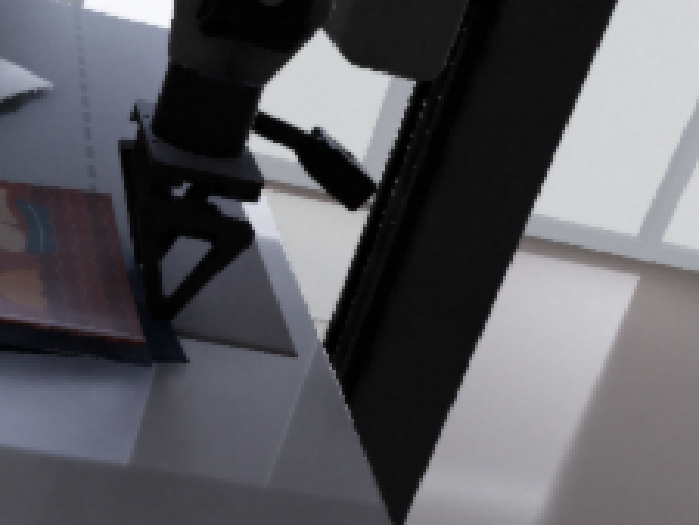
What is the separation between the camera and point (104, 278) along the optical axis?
715 mm

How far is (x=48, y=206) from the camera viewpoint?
764 millimetres

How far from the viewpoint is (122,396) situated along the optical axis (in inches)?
25.35

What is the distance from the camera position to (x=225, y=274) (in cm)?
81.8

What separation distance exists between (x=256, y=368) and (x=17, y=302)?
147mm

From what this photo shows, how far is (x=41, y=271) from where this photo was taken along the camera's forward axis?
0.697m

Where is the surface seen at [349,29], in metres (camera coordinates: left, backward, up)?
(0.001, -0.994, 0.188)

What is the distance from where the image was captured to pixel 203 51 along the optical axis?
26.00 inches

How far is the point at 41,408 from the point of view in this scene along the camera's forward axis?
60.8 centimetres

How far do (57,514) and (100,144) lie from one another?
0.480 m

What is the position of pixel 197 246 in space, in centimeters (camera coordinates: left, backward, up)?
(10.5, -84.5, 1.1)

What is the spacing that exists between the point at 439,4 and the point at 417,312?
0.300 meters

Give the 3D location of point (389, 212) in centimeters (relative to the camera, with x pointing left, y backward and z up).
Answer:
(-3.6, -115.5, 4.6)

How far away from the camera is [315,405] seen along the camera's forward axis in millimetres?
704

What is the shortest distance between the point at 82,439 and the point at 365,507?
0.146 metres

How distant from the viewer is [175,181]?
0.662 m
